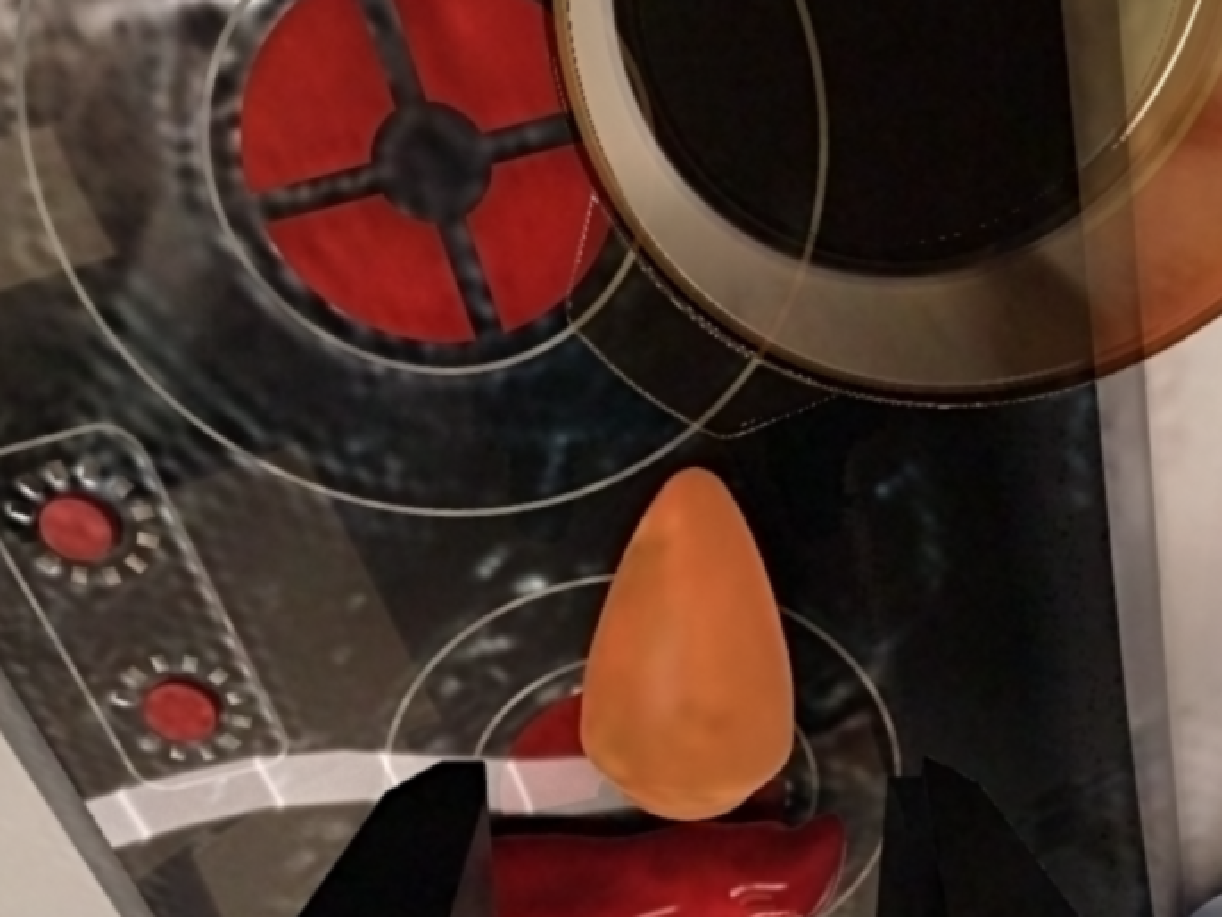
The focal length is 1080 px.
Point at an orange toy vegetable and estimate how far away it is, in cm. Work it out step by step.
Position in the image: (719, 685)
Opposite edges: (686, 469), (686, 820)
Span in the image = 820 − 469 = 351 px
Actual span ≈ 5.0 cm
Depth = focal length × actual span / span in the image = 1080 × 5.0 / 351 = 15.4 cm
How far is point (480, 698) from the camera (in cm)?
18.2
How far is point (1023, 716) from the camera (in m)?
0.184
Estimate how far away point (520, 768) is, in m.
0.188
